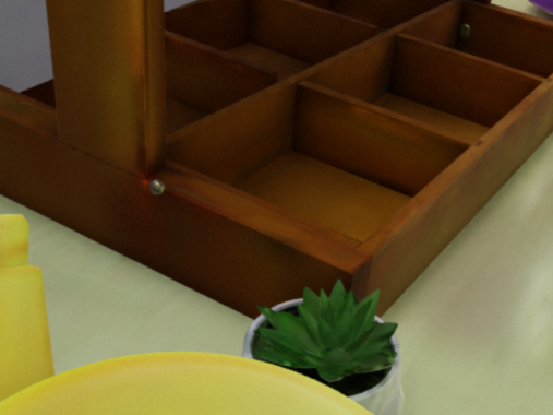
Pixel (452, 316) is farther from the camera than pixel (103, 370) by 22.0 cm.
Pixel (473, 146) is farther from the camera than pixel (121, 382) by 26.8 cm.
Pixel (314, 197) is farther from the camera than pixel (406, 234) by 9.7 cm.
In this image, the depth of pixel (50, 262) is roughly 37.1 cm.
